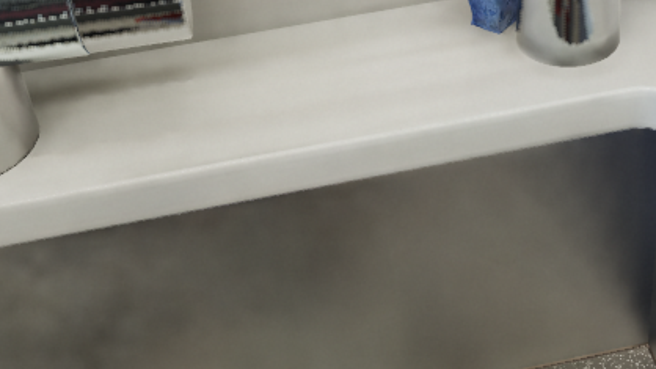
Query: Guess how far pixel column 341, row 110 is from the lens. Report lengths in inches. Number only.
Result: 17.4
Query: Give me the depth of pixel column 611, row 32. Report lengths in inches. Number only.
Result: 17.4
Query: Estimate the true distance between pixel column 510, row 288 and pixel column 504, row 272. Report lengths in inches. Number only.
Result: 0.5
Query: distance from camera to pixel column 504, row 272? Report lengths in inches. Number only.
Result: 19.3
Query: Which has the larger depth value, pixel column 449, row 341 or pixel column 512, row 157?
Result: pixel column 449, row 341
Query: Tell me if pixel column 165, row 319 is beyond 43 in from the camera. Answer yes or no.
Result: No
